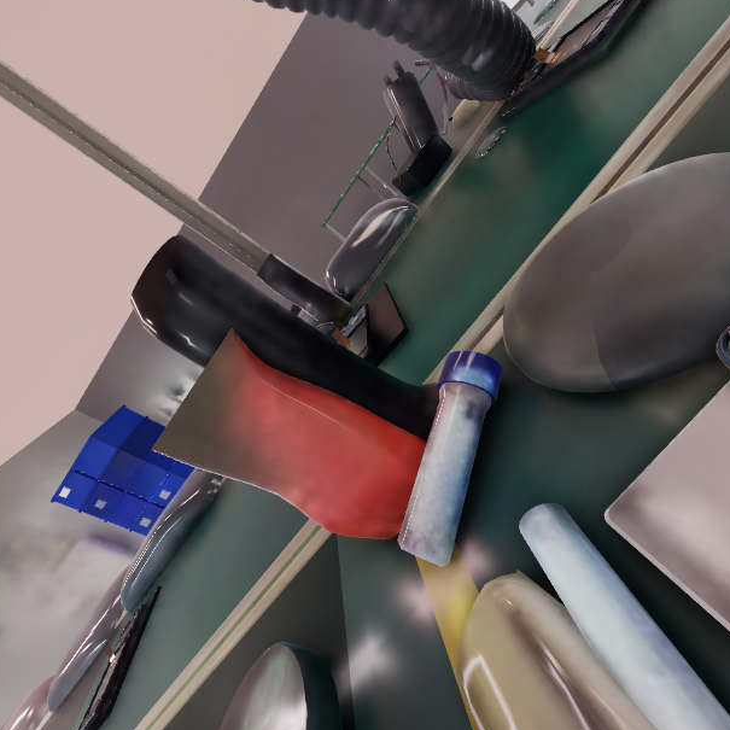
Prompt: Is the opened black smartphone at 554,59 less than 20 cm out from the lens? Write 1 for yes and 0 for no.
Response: 0

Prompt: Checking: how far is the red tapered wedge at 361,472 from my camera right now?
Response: The depth at the red tapered wedge at 361,472 is 20.4 cm.

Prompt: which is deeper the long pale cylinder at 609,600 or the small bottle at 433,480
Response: From the camera's viewpoint, the farther of the long pale cylinder at 609,600 and the small bottle at 433,480 is the small bottle.

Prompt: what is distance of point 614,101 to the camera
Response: The range from the camera to point 614,101 is 28.8 cm.

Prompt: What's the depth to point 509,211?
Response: In camera coordinates, point 509,211 has a depth of 33.6 cm.

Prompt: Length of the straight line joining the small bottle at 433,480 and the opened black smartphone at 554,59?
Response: distance from the small bottle at 433,480 to the opened black smartphone at 554,59 is roughly 55.5 cm

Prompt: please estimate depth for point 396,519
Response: In camera coordinates, point 396,519 has a depth of 21.2 cm.

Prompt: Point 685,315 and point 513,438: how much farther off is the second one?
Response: Point 513,438 sits deeper in the scene than point 685,315, by 5.7 cm.

